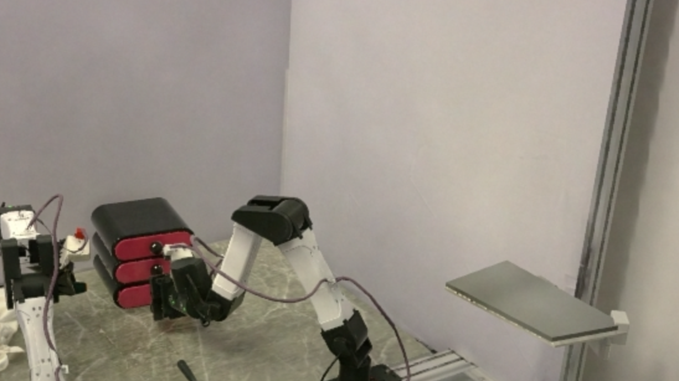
What depth would a depth sensor at the camera report for the hammer at (190, 377) (metres)? Leave out the unit. 1.96
Tell me how far into the scene the point at (57, 189) sits, measured from the camera. (Unit: metres) Leave out the unit. 2.30
Of the point at (405, 124) and the point at (41, 312), which one is farther from the camera? point at (405, 124)
Report the depth value at the point at (50, 82). (Unit: metres) Leave out the unit. 2.21
What is the distance between the camera and the point at (437, 340) (metres)? Leave out the unit. 2.23
Distance of the point at (186, 170) from the lens (metres)? Leave out the unit. 2.48
From the camera, how far is the point at (108, 376) (metres)? Leave out the unit. 1.97
The point at (108, 376) to the hammer at (190, 377), how far (metres)? Leave out the unit. 0.17
